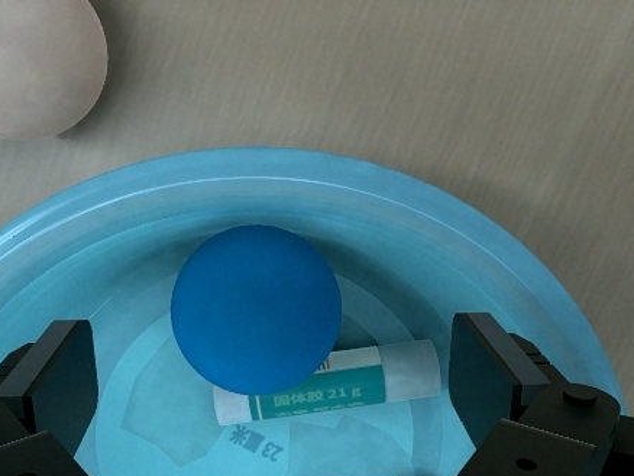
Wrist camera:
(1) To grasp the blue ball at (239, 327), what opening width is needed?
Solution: ~59mm.
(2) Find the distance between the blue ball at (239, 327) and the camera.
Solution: ~214mm.
